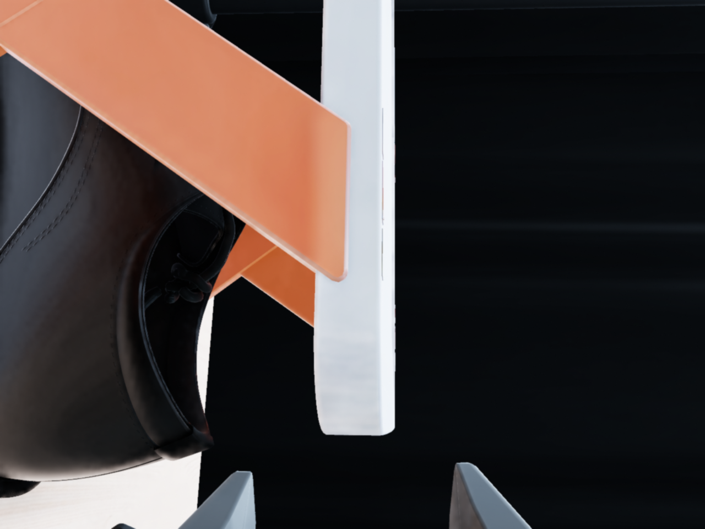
Measured against the claw, pixel column 198, row 159 lies left.
Aligning the fingers with pixel column 198, row 159, as seen in the wrist camera, takes a vertical move of 4.5 cm up.
In the plane at right angles to the fingers, the tool must move to align with pixel column 63, row 150 by 10.0 cm left and 2.5 cm up.
Along the camera's viewing axis, pixel column 139, row 316 is 20.4 cm out.
Only counting the approach direction, pixel column 63, row 150 is forward of the fingertip plane by 12.8 cm.
Projected onto the approach axis, the distance from the fingertips to pixel column 198, row 159 comes to 4.6 cm.
